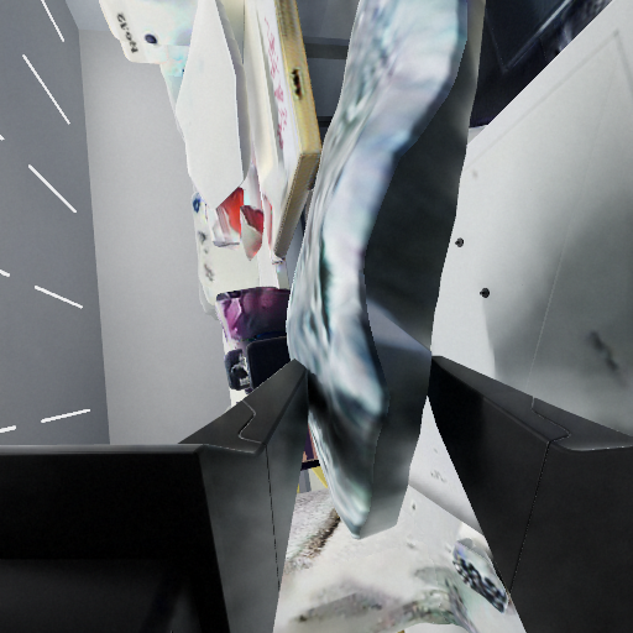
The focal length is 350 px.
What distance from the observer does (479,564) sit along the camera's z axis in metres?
0.207

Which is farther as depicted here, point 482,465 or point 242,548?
point 482,465

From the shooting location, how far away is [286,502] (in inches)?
2.89

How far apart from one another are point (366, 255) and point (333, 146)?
36 mm

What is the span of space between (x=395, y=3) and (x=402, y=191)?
0.150ft

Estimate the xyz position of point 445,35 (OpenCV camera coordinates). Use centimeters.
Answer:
(2.4, -5.3, 6.5)

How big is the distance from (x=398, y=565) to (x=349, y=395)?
0.939ft

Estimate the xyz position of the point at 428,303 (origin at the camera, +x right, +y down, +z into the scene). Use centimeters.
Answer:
(2.8, -0.3, 8.7)

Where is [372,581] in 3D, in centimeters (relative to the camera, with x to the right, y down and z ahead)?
(4.5, 21.2, 27.7)

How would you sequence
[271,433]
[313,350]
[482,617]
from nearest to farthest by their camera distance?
1. [271,433]
2. [313,350]
3. [482,617]

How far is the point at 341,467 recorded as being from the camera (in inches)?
3.44

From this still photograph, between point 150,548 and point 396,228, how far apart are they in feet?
0.216

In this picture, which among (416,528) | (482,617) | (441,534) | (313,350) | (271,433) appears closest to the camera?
(271,433)

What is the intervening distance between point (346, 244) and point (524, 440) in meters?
0.050

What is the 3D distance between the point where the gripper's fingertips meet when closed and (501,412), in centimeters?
4.7

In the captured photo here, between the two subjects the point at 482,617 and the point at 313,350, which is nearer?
the point at 313,350

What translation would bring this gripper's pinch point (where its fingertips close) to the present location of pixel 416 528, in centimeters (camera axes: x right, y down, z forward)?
(7.3, 16.7, 19.1)

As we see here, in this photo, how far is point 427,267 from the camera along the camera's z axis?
8.3 cm

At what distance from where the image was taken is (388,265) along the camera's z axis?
0.077 metres

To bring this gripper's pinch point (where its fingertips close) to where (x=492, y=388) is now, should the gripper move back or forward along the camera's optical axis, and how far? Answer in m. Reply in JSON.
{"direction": "back", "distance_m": 0.031}

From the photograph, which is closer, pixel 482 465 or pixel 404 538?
pixel 482 465

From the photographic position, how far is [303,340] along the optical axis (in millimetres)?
93

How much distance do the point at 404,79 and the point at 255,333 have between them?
1.813 ft

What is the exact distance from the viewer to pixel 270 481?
6.0cm

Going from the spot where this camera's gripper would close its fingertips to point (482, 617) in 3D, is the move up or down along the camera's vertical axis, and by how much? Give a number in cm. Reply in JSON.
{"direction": "down", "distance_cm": 18.9}

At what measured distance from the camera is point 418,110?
2.55 inches

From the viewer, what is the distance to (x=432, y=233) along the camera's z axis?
0.249 feet
